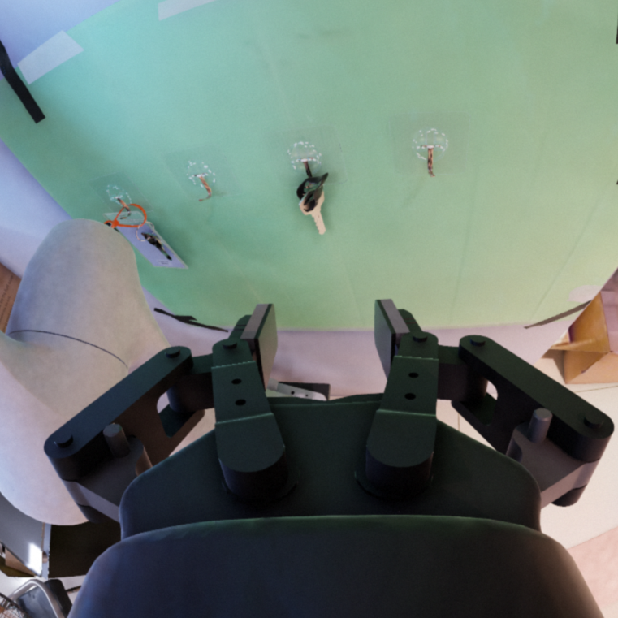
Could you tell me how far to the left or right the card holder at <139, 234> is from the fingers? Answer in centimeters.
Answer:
left: 20.7cm
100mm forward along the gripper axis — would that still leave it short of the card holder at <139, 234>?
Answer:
yep
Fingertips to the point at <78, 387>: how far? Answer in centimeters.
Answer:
17.1cm
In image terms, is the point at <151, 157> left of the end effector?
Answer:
yep
